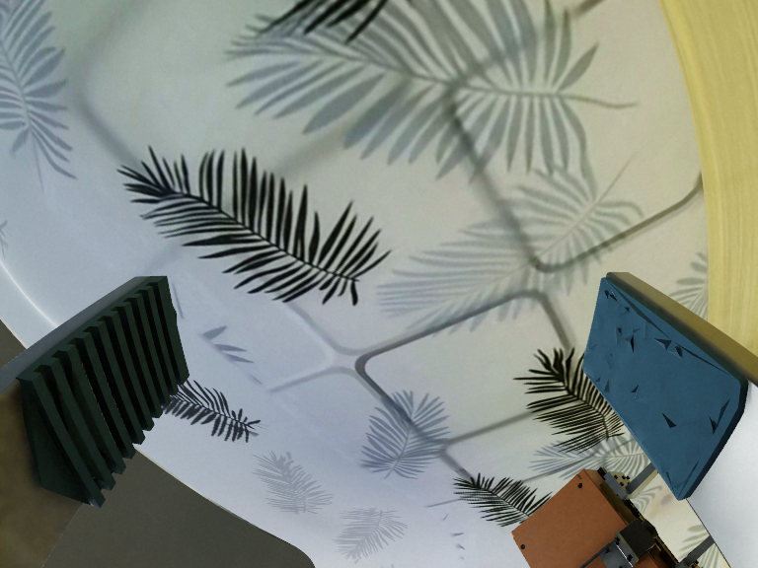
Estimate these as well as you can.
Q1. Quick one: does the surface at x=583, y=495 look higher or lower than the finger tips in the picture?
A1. lower

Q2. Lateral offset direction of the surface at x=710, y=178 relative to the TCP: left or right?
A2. right

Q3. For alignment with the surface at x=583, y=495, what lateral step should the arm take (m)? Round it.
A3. 0.16m right

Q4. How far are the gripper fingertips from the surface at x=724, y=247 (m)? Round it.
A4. 0.36m

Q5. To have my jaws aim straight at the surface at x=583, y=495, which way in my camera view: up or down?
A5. down

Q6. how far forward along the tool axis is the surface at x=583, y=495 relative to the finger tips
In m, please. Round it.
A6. 0.10m

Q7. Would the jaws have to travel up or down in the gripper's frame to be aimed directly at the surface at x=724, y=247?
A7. down

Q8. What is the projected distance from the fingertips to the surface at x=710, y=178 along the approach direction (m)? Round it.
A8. 0.19m

